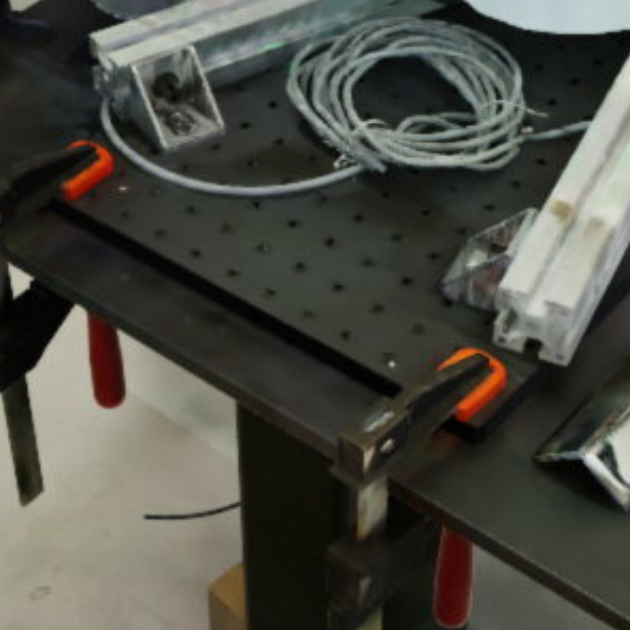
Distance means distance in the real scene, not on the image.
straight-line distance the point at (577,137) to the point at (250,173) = 18.9 centimeters
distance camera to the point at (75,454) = 187.8 centimeters
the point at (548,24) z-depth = 102.2 centimeters
